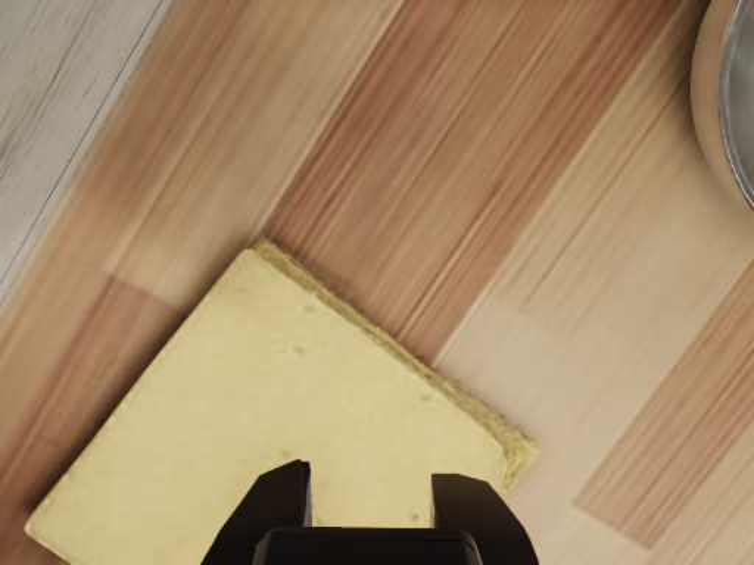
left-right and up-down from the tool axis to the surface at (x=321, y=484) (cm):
left by 1.5; down by 2.6
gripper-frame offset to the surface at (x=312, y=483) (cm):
left by 1.7; down by 2.6; forward by 6.4
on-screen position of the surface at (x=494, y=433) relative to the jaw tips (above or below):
above
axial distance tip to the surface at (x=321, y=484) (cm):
6.4
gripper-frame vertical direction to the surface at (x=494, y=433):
down
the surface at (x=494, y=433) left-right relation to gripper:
right
